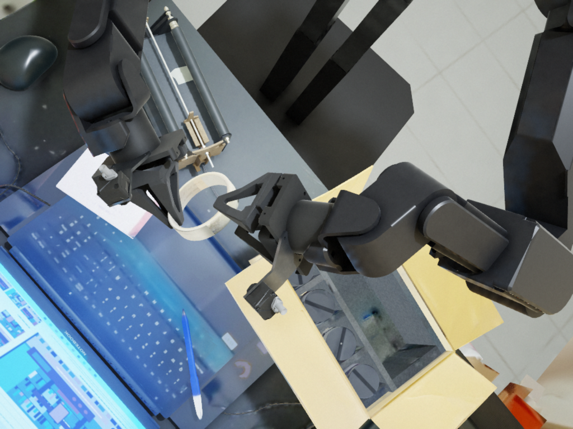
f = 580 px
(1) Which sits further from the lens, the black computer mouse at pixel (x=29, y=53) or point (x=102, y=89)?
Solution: the black computer mouse at pixel (x=29, y=53)
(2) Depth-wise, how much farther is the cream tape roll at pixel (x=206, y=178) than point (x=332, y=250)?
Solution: 5.8 inches
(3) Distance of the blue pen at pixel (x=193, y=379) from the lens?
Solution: 34.3 inches
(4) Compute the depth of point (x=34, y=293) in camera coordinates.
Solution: 33.0 inches
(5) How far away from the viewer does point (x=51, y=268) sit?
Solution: 33.7 inches
